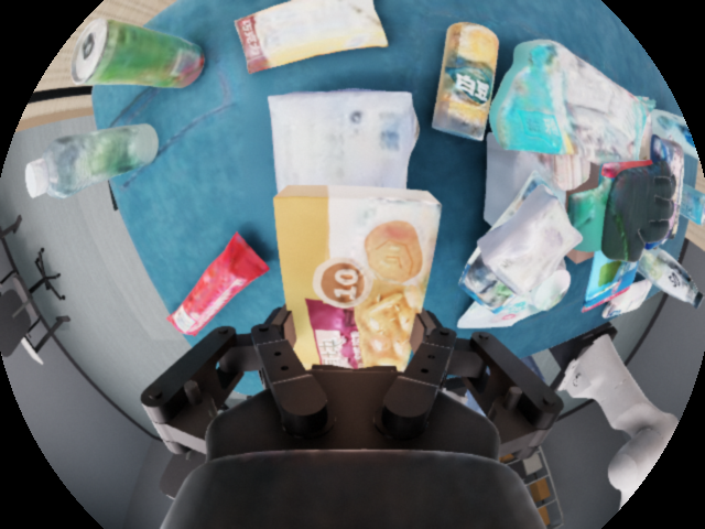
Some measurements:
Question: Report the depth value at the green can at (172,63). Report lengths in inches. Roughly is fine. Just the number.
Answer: 5

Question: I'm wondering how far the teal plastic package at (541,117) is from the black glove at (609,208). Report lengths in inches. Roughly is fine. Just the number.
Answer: 5

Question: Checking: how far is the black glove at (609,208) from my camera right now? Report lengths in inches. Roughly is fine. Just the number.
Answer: 6

